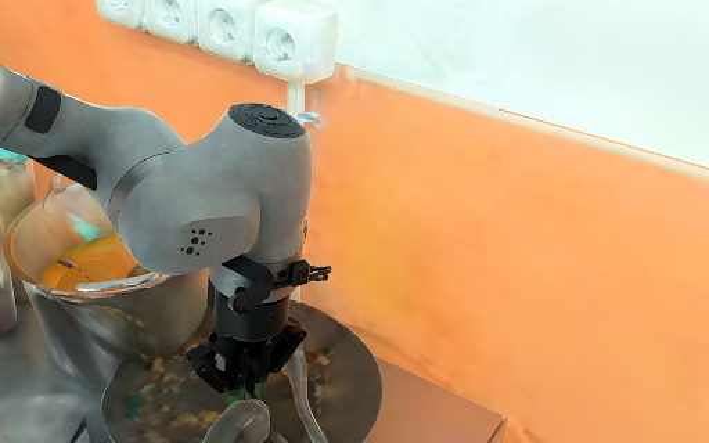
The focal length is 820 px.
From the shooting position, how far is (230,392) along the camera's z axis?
869mm

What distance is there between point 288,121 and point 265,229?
0.316ft

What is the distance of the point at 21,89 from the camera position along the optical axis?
2.102 feet

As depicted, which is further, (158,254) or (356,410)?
(356,410)

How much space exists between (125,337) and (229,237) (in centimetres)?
31.5

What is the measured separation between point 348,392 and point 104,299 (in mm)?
287

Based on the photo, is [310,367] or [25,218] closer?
[310,367]

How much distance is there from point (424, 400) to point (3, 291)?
54.7 cm

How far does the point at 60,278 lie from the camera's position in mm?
1060

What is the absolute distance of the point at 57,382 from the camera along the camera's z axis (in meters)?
0.990

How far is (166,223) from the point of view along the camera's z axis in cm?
64.8

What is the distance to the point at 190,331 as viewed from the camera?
3.235 feet

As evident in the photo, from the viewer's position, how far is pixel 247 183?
0.682 metres

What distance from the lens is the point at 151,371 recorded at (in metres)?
0.941

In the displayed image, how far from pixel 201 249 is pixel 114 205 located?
0.082 metres

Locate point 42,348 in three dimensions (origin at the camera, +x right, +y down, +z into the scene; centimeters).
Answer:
(-39.8, 16.2, 104.2)

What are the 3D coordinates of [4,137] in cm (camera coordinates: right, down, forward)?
(-28.1, -6.7, 65.6)

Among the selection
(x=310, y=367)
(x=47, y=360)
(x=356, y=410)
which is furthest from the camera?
(x=47, y=360)

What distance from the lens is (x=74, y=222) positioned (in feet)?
3.609

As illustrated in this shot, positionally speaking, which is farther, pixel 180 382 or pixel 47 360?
pixel 47 360

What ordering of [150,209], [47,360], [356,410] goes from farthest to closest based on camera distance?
1. [47,360]
2. [356,410]
3. [150,209]

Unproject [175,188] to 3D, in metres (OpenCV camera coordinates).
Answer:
(-0.143, -0.026, 0.652)

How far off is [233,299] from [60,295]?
0.915 ft
